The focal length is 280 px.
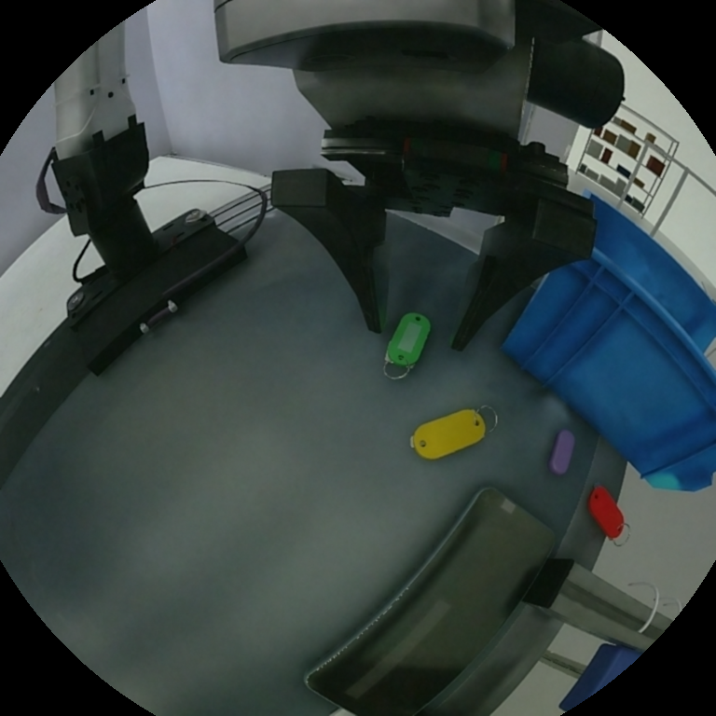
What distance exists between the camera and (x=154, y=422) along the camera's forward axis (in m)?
0.159

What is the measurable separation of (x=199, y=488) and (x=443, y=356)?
0.183 m

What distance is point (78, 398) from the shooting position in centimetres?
16.1

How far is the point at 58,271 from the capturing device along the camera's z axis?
0.274 metres

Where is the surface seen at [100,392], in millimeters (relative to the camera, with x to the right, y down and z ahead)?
(-216, 29, 167)

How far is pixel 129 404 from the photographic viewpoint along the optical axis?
0.538ft

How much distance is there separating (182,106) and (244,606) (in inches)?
39.62

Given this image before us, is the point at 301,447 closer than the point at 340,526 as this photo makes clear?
No

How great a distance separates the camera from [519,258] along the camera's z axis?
0.085 metres

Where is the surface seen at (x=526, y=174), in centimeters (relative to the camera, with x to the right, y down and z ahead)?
(5.1, -5.5, 6.2)

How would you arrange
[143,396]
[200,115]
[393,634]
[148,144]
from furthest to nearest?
1. [148,144]
2. [200,115]
3. [143,396]
4. [393,634]

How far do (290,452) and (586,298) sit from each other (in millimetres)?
195

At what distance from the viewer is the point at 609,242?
7.26 inches

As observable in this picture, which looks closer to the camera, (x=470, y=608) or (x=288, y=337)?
(x=470, y=608)

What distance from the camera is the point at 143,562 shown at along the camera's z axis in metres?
0.106

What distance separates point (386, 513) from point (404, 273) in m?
0.192

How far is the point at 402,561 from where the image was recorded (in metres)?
0.123
